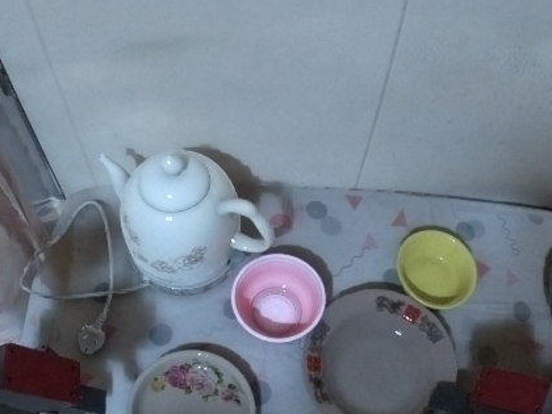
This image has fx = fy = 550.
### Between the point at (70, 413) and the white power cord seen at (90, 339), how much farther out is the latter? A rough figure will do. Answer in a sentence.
The distance from the camera to the white power cord seen at (90, 339) exceeds that to the point at (70, 413) by 11 centimetres.

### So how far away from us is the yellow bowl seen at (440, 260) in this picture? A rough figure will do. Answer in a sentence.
Along the camera's viewing axis, the yellow bowl seen at (440, 260) is 78 centimetres out.

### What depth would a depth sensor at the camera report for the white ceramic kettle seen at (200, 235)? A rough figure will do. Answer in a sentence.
The distance between the lens and the white ceramic kettle seen at (200, 235) is 63 centimetres.

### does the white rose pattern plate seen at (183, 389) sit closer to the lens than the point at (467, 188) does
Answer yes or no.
yes

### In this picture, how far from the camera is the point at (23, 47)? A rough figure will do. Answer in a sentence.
The range from the camera to the point at (23, 47) is 57 centimetres.

